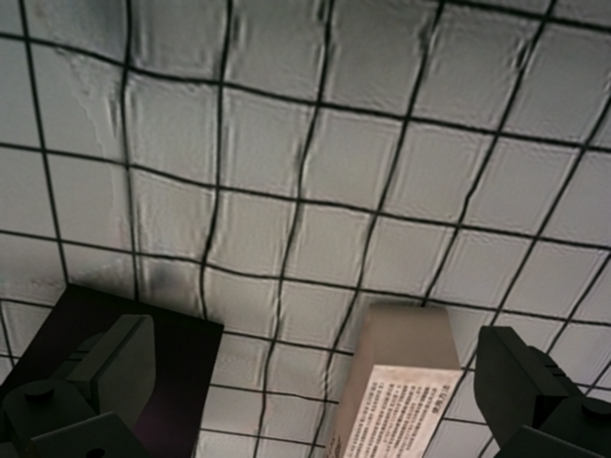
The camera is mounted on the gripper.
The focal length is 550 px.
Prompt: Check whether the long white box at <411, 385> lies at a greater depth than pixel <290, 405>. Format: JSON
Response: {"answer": false}

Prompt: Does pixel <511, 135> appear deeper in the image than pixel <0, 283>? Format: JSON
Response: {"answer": false}

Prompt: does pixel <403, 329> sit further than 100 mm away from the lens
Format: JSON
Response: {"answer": true}

